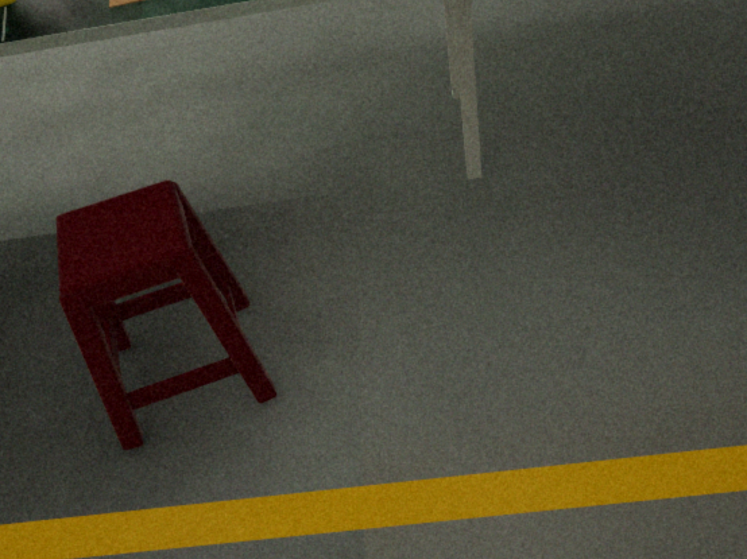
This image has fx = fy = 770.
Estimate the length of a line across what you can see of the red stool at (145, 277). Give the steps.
Physical size: about 44.5 cm
Endpoints: (117, 196), (186, 391)
Size in the image = sqrt((186 - 117)^2 + (391 - 196)^2) = 207 px
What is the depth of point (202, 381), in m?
1.707
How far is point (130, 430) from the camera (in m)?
1.704
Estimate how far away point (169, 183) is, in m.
1.644
